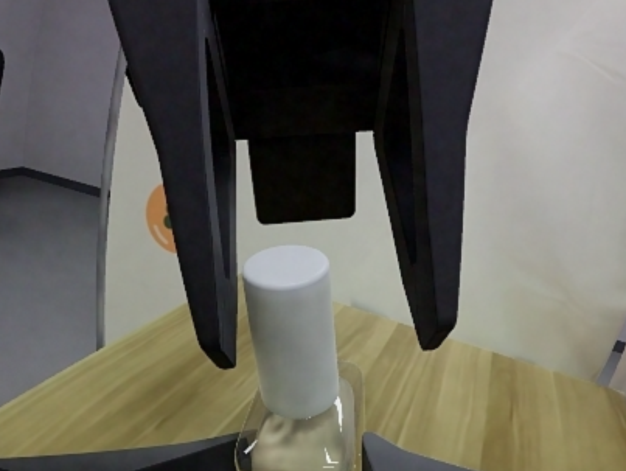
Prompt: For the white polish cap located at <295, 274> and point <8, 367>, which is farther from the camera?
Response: The more distant is point <8, 367>.

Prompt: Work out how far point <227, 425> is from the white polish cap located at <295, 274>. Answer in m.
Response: Best guess: 0.36 metres.

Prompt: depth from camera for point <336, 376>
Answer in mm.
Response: The depth is 91 millimetres.

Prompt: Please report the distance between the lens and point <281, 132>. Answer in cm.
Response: The camera is 14 centimetres from point <281, 132>.

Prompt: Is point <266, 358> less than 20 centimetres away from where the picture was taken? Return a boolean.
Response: True

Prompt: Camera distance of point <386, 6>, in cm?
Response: Looks like 11 centimetres.

